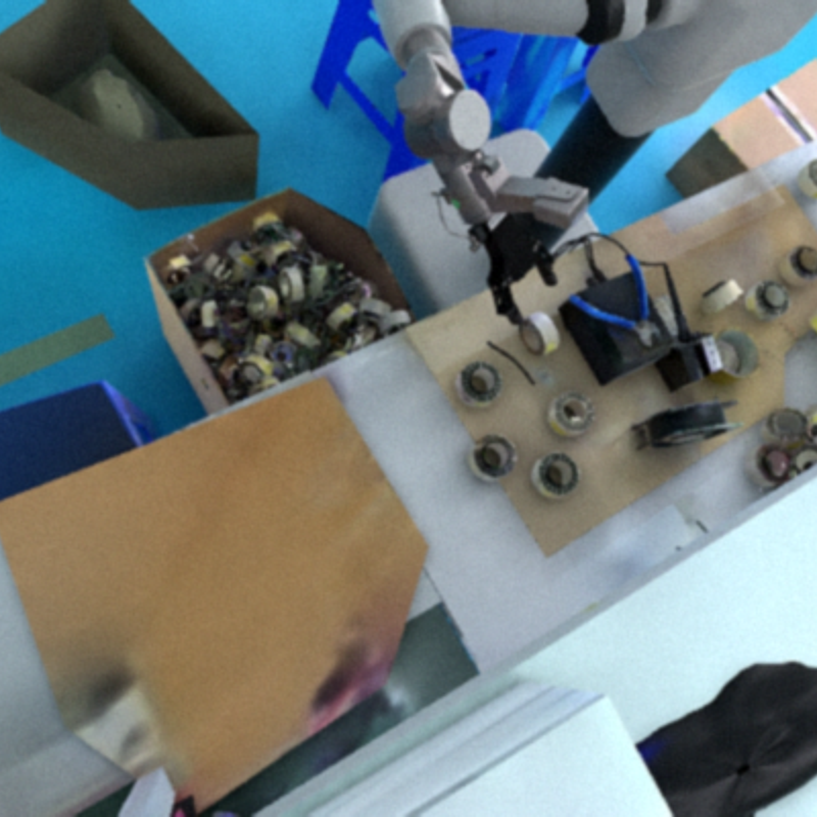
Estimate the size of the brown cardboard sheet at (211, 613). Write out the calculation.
Actual size: about 54.4 cm
Opposite edges: (47, 677), (420, 533)
Size in pixels = sqrt((420 - 47)^2 + (677 - 533)^2) = 400 px
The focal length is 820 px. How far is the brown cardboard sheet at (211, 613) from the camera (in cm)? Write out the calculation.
Depth = focal length * actual size / size in pixels = 820 * 54.4 / 400 = 111.5 cm
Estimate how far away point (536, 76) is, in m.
2.141
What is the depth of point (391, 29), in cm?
105.2
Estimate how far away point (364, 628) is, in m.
1.169
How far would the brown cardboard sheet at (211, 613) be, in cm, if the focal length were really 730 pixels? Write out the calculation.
Depth = focal length * actual size / size in pixels = 730 * 54.4 / 400 = 99.3 cm
